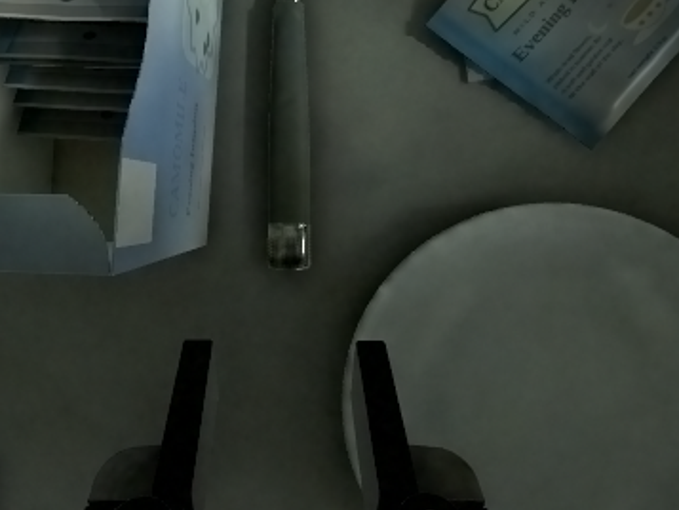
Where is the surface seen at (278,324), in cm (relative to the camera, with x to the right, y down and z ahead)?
(-2.5, 2.5, 19.4)

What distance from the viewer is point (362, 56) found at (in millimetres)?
182

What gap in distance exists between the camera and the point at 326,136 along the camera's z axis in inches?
7.31

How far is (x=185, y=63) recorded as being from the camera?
141mm

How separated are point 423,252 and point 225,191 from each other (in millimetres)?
77

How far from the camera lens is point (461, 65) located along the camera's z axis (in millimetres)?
184

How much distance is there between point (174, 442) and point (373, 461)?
0.04 metres

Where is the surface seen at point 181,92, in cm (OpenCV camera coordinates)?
(-4.8, -5.0, 14.0)

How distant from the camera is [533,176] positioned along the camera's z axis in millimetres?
189

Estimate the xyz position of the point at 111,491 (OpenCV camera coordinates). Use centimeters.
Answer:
(-4.2, 4.3, 9.2)

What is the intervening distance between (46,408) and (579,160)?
0.23 m

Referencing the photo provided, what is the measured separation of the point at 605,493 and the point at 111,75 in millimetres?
222

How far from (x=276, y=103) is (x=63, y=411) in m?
0.15

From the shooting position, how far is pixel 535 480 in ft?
0.65

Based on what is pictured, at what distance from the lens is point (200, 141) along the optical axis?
0.17 metres

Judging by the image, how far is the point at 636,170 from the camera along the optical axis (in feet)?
0.62

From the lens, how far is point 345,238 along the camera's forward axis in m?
0.19
